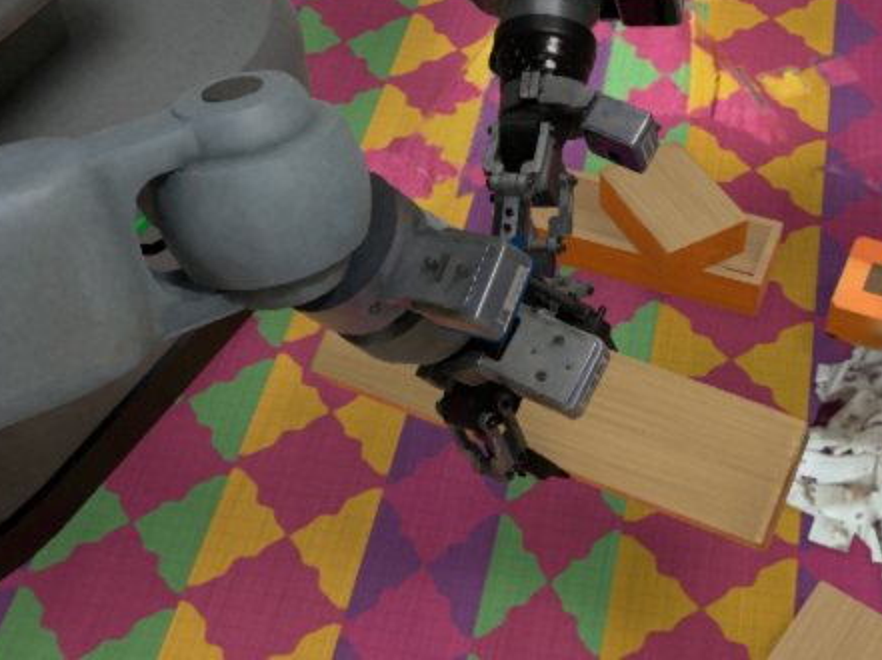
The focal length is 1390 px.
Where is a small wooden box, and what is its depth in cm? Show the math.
Location: (651, 209)
Edge pixels: (632, 244), (711, 178)
Size in pixels = √((711 − 632)² + (244 − 178)²) = 103 px
Physical size ≈ 8.6 cm
Depth = focal length × physical size / size in pixels = 1390 × 8.6 / 103 = 116.1 cm
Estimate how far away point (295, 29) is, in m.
1.06
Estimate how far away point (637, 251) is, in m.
1.16
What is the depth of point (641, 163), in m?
0.89
